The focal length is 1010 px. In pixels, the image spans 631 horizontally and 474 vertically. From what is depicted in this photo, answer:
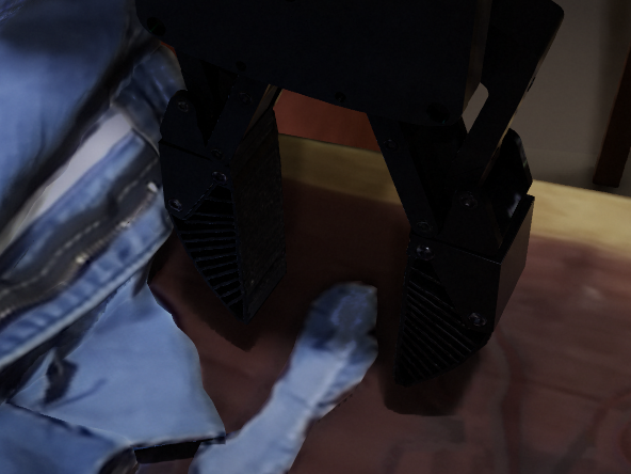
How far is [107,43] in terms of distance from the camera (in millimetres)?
363

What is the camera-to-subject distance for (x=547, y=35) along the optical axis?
21.7cm

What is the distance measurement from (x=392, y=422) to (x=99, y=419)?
9.5cm

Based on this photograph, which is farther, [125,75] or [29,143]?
[125,75]

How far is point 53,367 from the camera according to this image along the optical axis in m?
0.330

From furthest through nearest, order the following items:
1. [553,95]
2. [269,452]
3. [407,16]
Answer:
[553,95] → [269,452] → [407,16]

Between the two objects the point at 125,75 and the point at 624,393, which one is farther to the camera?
the point at 125,75

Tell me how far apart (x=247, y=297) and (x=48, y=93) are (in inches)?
4.01

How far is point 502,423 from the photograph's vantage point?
332 millimetres

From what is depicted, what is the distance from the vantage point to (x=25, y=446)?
30.0 cm

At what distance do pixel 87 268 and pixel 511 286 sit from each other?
0.482ft

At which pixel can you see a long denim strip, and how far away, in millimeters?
(240, 469), 314 millimeters

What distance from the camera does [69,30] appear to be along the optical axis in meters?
0.363

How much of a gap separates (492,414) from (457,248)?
97 mm

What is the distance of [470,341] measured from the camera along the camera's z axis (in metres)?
0.283

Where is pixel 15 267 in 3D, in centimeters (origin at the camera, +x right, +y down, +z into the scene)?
(-10.2, 1.0, 34.1)

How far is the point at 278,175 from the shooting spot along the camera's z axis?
12.20 inches

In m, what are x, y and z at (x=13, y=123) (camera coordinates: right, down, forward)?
(-0.101, -0.038, 0.336)
